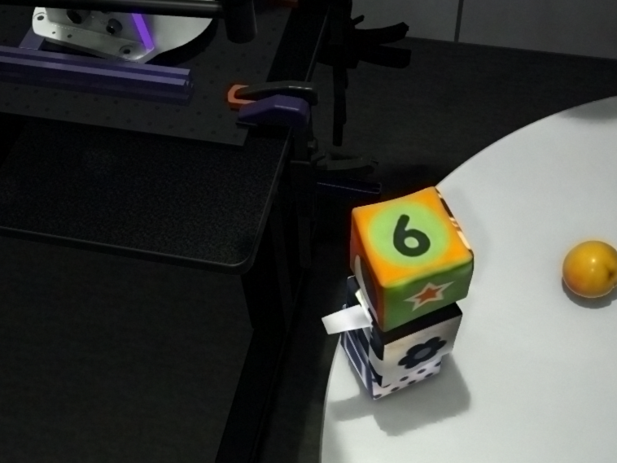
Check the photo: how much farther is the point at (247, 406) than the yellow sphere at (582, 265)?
About 0.64 metres.
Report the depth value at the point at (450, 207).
About 0.96 metres.
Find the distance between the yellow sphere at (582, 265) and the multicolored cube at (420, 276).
About 0.29 metres.
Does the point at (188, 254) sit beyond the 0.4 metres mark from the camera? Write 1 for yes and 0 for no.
1
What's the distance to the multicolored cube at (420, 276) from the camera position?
About 0.64 metres.
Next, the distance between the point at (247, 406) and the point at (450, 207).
About 0.69 metres.
